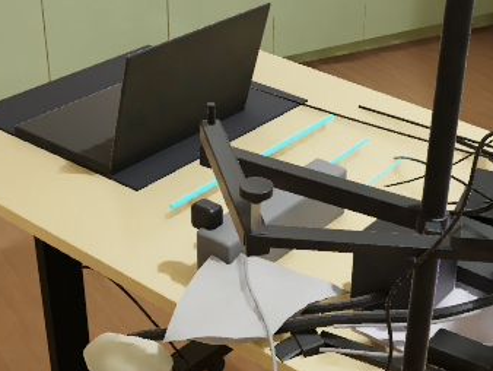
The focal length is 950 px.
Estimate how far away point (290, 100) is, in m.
1.844
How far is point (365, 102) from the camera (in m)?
1.869
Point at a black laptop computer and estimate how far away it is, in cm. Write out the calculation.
Location: (220, 60)
Opposite edges: (51, 150), (260, 45)
Span in pixels = √((260 - 51)² + (150 - 45)²) = 234 px
Actual span ≈ 40.6 cm
Distance = focal length · actual span / span in pixels = 950 · 40.6 / 234 = 164.8 cm
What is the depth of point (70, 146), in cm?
160.2
